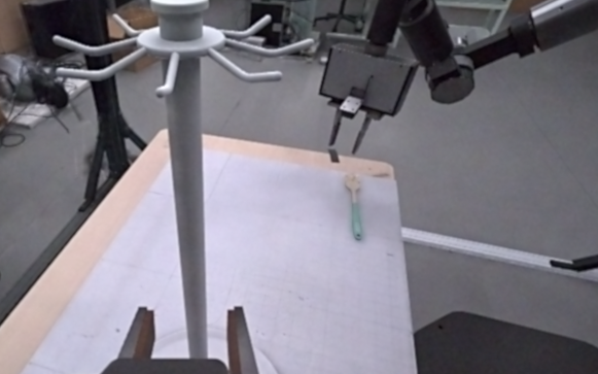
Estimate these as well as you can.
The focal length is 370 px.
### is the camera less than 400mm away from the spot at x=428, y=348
no

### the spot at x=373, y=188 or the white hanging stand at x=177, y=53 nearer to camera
The white hanging stand at x=177, y=53 is the nearer one.

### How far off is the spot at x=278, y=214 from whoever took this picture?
About 723mm.

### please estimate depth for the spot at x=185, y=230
About 223mm.

